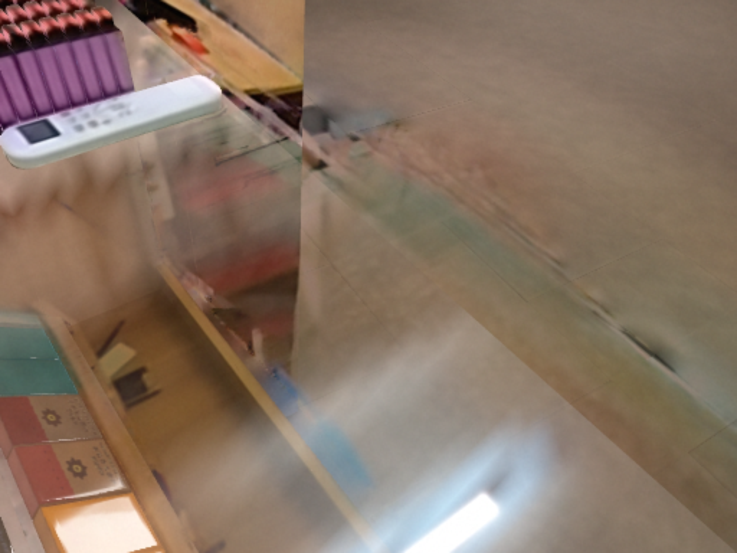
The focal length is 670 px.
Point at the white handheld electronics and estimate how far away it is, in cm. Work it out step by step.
Position in the image: (195, 91)
Edges: (4, 152), (221, 90)
Size in pixels = √((221 − 4)² + (152 − 90)²) = 226 px
True size ≈ 14.3 cm
Distance from the camera = focal length × true size / size in pixels = 670 × 14.3 / 226 = 42.4 cm
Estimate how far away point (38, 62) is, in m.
0.41
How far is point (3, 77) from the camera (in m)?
0.41
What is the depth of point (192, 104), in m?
0.46
